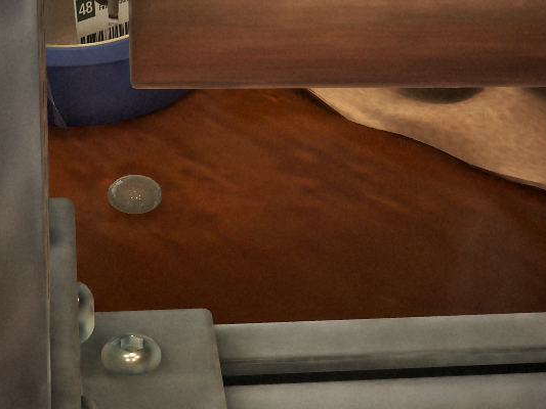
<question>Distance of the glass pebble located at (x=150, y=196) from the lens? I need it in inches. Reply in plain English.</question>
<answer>Somewhere near 18.2 inches.</answer>
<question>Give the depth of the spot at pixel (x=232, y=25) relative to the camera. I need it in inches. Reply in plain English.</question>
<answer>Roughly 9.6 inches from the viewpoint.</answer>
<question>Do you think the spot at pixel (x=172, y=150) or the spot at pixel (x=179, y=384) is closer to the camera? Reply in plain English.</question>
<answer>The nearer one is the spot at pixel (x=179, y=384).</answer>
